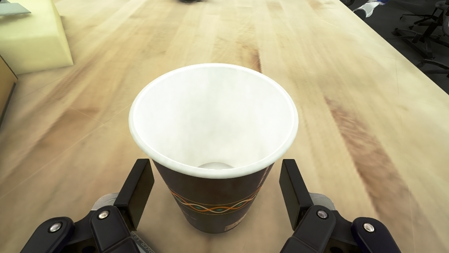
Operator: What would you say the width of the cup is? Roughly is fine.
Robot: Approximately 0.08 m.
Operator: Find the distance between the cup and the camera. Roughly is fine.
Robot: Approximately 0.09 m.
